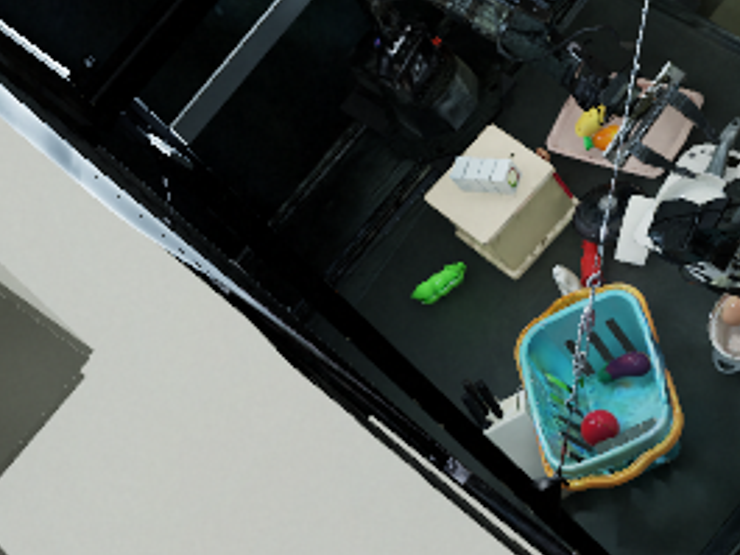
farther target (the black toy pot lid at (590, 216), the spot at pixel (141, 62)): The black toy pot lid at (590, 216).
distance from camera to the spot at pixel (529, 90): 2.7 m.
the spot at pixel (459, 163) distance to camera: 2.5 m.
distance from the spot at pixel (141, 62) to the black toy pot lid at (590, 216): 1.5 m.
